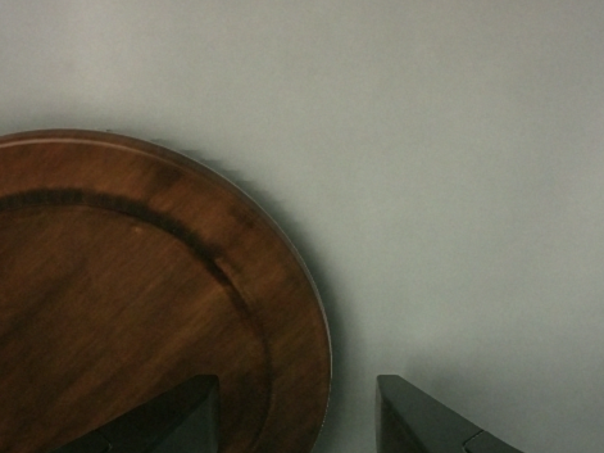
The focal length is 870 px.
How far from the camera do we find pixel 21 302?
0.159 m

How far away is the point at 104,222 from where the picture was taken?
153 mm

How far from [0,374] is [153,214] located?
0.046 metres

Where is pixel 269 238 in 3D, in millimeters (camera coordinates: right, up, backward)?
(-6, -2, -151)

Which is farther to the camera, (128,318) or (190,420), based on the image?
(128,318)

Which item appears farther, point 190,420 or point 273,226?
point 273,226

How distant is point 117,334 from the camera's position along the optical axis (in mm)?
161

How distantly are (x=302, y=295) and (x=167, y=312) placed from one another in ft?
0.082

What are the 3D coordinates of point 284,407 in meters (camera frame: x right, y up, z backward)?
(-0.003, -0.034, -0.164)

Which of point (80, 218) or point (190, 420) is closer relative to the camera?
point (190, 420)

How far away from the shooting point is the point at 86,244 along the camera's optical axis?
15.4 centimetres

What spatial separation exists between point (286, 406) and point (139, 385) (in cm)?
2.8

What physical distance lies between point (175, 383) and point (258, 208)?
0.039m

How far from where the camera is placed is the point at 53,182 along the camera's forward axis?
0.485 feet

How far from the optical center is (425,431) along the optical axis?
11.9cm

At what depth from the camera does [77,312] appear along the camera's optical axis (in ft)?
0.525

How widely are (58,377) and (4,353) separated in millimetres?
11

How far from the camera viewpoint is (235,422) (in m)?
0.169

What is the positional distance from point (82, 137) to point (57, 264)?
0.025m

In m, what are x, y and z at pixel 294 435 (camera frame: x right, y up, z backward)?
(-0.001, -0.040, -0.167)

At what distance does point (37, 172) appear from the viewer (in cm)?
14.7
